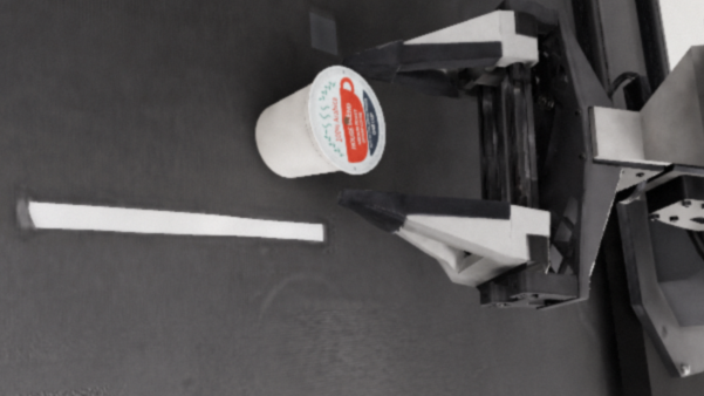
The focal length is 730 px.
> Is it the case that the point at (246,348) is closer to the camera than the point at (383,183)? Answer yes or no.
yes
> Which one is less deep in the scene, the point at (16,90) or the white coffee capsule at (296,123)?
point at (16,90)
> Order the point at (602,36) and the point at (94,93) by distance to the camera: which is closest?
point at (94,93)
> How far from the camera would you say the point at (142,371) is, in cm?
28.3
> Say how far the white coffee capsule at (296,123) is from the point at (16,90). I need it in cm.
11.1
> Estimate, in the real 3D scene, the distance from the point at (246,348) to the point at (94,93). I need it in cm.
12.5
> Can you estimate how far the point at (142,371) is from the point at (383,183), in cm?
17.8
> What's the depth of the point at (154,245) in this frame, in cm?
29.6
